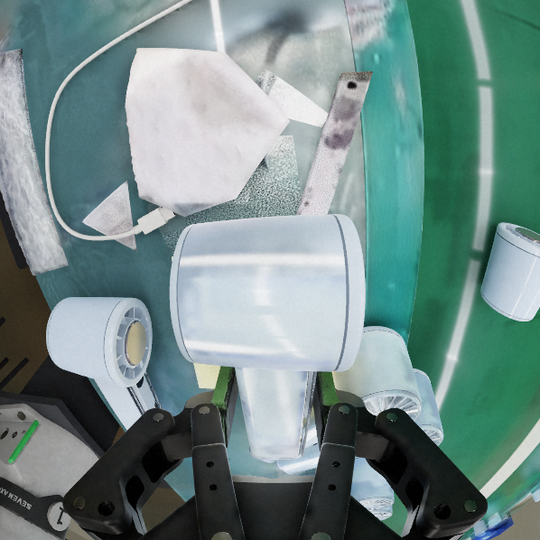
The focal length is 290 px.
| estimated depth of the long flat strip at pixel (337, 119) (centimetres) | 14 |
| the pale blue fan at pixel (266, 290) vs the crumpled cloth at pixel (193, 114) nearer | pale blue fan |
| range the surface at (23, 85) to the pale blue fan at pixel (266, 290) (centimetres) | 22 |
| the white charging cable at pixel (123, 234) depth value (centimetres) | 17 |
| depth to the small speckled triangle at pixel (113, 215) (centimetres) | 17 |
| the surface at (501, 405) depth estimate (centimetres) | 29 |
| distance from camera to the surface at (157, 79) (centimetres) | 13 |
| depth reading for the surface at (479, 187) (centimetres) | 18 |
